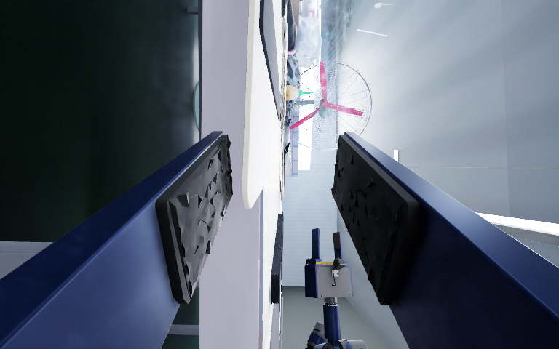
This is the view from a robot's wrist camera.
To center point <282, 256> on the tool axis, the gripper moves 0.2 cm right and 19.6 cm down.
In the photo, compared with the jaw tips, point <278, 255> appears lower.
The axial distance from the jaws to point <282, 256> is 16.3 cm.
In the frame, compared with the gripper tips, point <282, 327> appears lower.
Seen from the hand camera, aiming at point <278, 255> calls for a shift down.
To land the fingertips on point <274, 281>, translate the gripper 0.8 cm left, 18.9 cm down and 11.5 cm forward.
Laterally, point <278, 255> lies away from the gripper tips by 0.3 cm left.
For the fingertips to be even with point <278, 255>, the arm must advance 16.6 cm.
